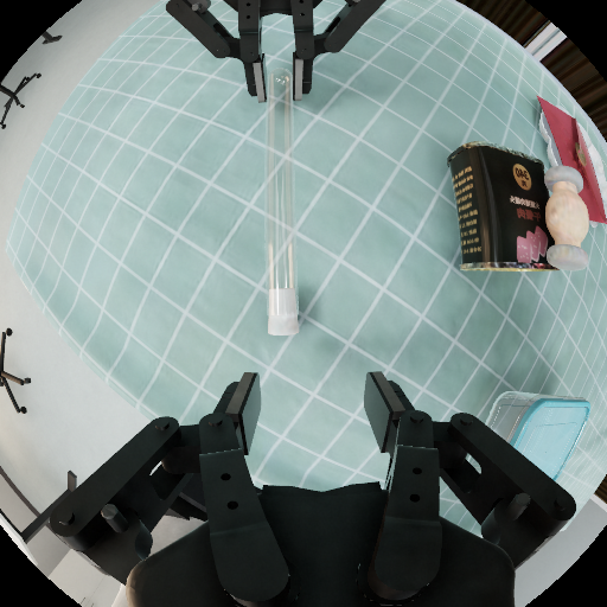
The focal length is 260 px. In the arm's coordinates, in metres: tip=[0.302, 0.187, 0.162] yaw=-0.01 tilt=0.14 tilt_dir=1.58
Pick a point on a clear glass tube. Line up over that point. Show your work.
Clear glass tube: pixel (278, 208)
Spot straight below the gripper: (310, 355)
Error right in the image ≈ -0.021 m
Error up in the image ≈ 0.099 m
Image right, in the arm's axes = (cos(yaw), sin(yaw)) = (cos(-0.01), sin(-0.01)) = (1.000, -0.010)
Image up, in the arm's axes = (-sin(yaw), cos(yaw)) = (0.010, 1.000)
Move = error right * image right + error up * image up = -0.021 * (1.000, -0.010) + 0.099 * (0.010, 1.000) = (-0.020, 0.099) m
Target = tip + move = (0.302, 0.187) + (-0.020, 0.099) = (0.282, 0.286) m
Distance to move = sqrt((-0.020)^2 + 0.099^2) = 0.101 m
Already lined up (within 0.02 m)? 0.101 >= 0.02, so no
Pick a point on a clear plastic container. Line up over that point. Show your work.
Clear plastic container: pixel (503, 420)
Spot straight below the gripper: (310, 355)
Error right in the image ≈ 0.171 m
Error up in the image ≈ -0.063 m
Image right, in the arm's axes = (cos(yaw), sin(yaw)) = (cos(-0.01), sin(-0.01)) = (1.000, -0.010)
Image up, in the arm's axes = (-sin(yaw), cos(yaw)) = (0.010, 1.000)
Move = error right * image right + error up * image up = 0.171 * (1.000, -0.010) + (-0.063) * (0.010, 1.000) = (0.170, -0.065) m
Target = tip + move = (0.302, 0.187) + (0.170, -0.065) = (0.472, 0.122) m
Distance to move = sqrt(0.170^2 + (-0.065)^2) = 0.182 m
Already lined up (within 0.02 m)? 0.182 >= 0.02, so no
